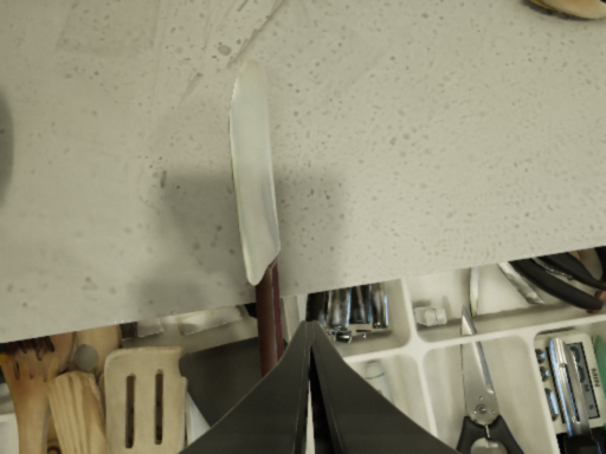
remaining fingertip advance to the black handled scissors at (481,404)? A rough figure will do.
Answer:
6cm from the fingertips.
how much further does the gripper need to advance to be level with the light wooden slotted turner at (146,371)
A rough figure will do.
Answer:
6cm from the fingertips.
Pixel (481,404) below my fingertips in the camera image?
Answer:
Yes.
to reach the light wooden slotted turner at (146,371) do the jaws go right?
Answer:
no
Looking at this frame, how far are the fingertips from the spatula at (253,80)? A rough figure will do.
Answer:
The fingertips are 10cm from the spatula at (253,80).
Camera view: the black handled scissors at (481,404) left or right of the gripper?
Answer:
Hmm, right.
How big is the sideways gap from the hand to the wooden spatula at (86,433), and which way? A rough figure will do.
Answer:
Roughly 16cm to the left.
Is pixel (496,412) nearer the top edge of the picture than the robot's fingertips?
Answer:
No.
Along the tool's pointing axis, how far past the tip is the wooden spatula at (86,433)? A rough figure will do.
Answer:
Still 3cm.
